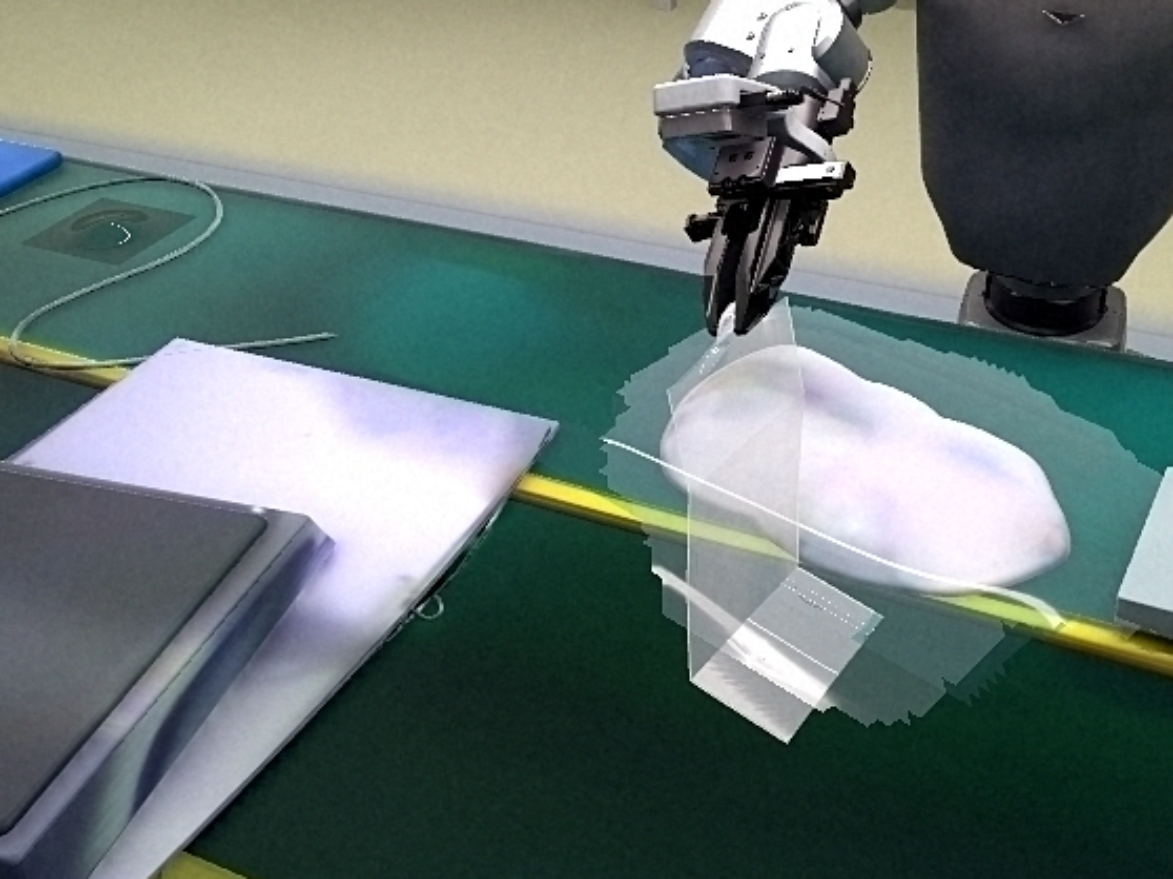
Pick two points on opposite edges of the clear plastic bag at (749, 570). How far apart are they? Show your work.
Actual size ≈ 23.3 cm
Edge pixels: (728, 307), (762, 727)
Size in the image = √((762 − 728)² + (727 − 307)²) = 421 px
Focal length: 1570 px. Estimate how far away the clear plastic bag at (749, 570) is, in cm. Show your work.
Distance = focal length × actual size / size in the image = 1570 × 23.3 / 421 = 86.9 cm
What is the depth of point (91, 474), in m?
1.089
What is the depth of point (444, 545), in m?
0.995
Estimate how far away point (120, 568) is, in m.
0.893
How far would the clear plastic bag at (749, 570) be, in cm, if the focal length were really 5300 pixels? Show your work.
Distance = focal length × actual size / size in the image = 5300 × 23.3 / 421 = 293.3 cm
